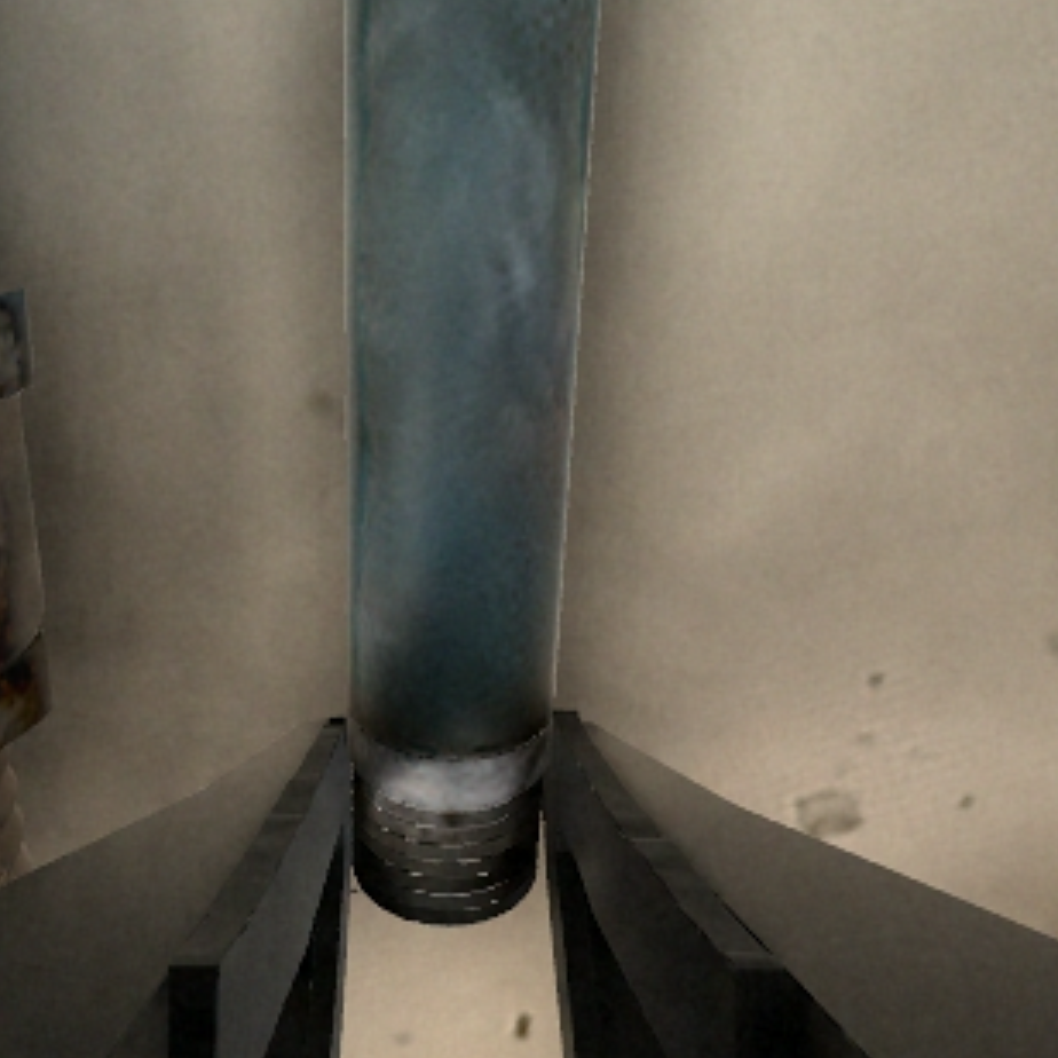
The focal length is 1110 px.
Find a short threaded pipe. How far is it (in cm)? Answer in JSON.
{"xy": [448, 66], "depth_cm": 8.4}
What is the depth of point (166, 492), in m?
0.12
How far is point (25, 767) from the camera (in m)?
0.13
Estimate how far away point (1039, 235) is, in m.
0.11
